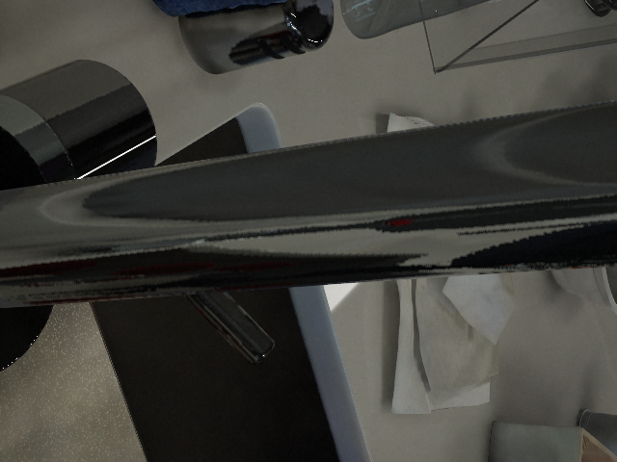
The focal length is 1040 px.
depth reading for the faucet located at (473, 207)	14.1 centimeters
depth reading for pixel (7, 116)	25.7 centimeters
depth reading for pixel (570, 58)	89.6 centimeters
